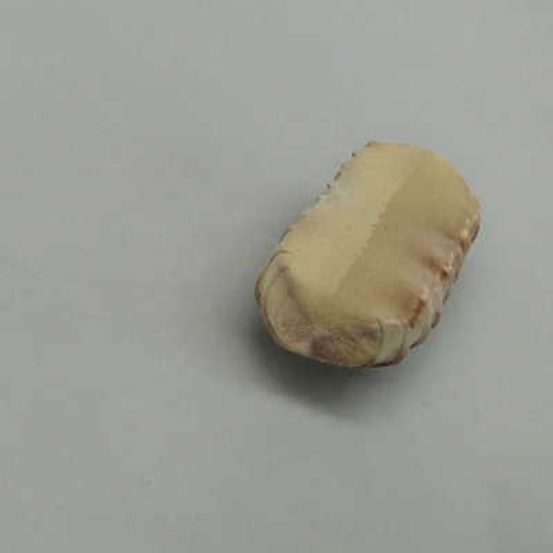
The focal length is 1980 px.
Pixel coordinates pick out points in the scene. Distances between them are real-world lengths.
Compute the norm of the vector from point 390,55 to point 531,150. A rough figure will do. 9 cm
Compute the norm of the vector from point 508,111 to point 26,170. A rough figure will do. 29 cm
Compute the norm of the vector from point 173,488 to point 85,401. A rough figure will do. 5 cm
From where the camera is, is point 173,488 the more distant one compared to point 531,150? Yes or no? no
